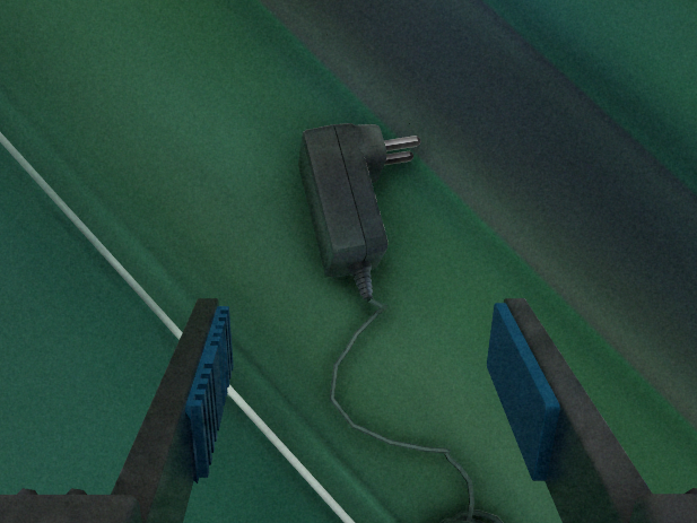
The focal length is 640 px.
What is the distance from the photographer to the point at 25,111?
11.66 inches

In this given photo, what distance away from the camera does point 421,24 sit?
34.5 centimetres

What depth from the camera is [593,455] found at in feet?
0.399

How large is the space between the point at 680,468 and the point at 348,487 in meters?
0.151

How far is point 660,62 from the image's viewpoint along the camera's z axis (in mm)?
361

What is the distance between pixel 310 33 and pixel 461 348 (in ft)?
0.588

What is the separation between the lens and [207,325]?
163 mm

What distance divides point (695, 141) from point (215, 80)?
25.5 cm

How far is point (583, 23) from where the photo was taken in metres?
0.362

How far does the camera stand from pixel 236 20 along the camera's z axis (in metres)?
0.329

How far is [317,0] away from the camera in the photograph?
1.117ft

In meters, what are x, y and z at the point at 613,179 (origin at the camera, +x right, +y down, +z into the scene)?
(0.136, -0.042, 0.333)

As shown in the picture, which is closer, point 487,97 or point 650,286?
point 650,286

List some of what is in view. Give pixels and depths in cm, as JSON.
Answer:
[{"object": "black power adapter", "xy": [323, 164], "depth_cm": 27.2}]

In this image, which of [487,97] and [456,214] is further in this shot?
[487,97]

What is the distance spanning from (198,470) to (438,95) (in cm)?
24.6

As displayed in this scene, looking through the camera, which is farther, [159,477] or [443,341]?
[443,341]

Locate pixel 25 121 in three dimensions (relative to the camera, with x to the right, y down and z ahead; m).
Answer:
(-0.152, -0.066, 0.295)
